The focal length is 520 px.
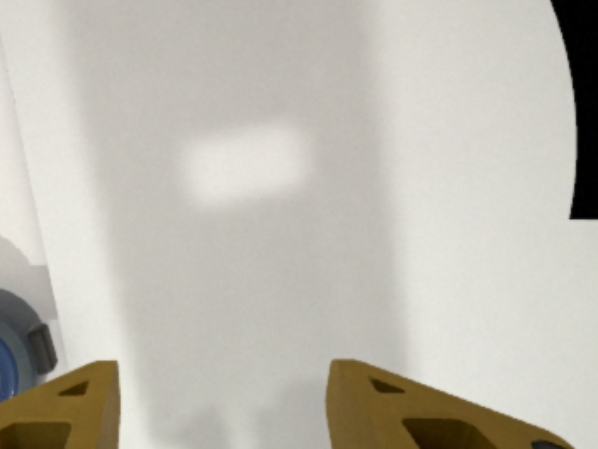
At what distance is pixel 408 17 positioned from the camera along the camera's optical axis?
0.827 ft

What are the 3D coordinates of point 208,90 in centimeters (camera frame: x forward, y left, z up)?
(23.9, 4.4, 6.4)

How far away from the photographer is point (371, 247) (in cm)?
26.8

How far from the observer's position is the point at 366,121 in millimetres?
257

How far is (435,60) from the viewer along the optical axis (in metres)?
0.26

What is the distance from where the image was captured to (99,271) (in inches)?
9.60

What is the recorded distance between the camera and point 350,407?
9.7cm

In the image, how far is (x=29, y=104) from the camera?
8.78 inches

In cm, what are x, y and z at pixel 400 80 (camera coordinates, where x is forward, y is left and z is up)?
(25.6, -4.5, 6.9)

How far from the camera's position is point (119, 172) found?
23.7 centimetres

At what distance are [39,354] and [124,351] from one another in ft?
0.13

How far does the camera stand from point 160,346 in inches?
10.10

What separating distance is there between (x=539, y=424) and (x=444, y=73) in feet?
0.58

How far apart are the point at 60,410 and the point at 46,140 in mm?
185

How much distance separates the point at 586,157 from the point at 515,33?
10.92 inches

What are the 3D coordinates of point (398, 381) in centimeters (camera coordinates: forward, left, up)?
(9.9, -1.5, -2.6)
